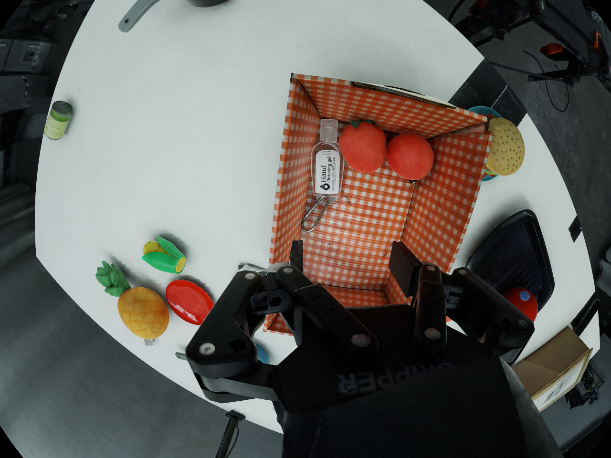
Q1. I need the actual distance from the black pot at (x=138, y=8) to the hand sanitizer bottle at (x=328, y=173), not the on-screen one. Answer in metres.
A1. Close to 0.31 meters.

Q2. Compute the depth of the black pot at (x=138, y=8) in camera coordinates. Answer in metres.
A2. Roughly 0.16 meters from the viewpoint.

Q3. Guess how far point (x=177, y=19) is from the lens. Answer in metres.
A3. It's 0.23 meters away.

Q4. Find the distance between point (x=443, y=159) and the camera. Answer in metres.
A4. It's roughly 0.23 meters from the lens.

